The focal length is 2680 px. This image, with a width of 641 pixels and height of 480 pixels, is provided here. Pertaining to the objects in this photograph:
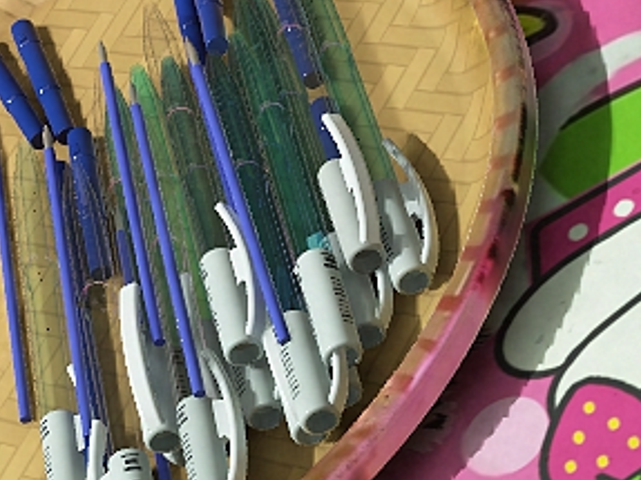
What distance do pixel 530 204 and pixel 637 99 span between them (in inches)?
1.51

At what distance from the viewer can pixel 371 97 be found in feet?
2.35

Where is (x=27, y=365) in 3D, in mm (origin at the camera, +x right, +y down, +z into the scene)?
(-78, 34, 718)

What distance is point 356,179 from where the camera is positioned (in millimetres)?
670

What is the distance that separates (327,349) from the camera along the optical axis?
2.111 feet

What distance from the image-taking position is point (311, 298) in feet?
2.15

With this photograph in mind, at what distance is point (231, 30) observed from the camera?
0.76 metres

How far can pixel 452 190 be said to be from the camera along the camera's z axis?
2.233ft

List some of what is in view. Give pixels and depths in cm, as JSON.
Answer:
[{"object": "pen casing", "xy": [197, 429], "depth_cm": 64.7}, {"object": "white capped clear pen barrel", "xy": [237, 295], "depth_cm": 66.8}]

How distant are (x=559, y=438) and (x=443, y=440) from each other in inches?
1.22

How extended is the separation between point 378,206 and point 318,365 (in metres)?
0.05

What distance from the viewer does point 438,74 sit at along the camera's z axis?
27.93 inches

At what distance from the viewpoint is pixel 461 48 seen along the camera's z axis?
70.8 cm

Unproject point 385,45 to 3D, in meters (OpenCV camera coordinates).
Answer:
(0.018, -0.053, 0.727)
